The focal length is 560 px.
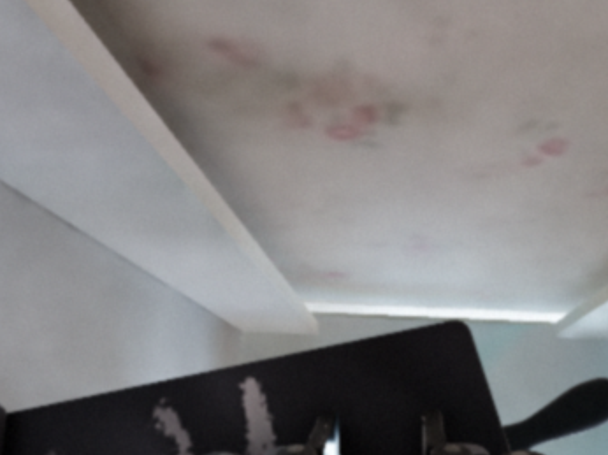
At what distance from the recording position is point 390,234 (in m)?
0.476

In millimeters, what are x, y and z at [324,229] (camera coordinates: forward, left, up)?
(483, -23, -5)

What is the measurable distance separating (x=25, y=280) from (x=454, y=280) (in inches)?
15.71

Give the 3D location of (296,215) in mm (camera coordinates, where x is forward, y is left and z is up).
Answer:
(459, 0, 6)

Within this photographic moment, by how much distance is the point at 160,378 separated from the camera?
51.5cm

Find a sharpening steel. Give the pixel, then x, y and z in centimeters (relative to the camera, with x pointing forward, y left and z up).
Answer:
(596, 394), at (28.2, -16.5, -9.4)

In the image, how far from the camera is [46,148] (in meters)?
0.287

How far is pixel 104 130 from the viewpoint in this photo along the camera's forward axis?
0.862 ft

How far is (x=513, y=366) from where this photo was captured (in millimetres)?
661

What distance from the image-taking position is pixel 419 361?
0.698ft

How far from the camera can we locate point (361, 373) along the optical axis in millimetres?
214

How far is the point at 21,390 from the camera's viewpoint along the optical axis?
344 mm
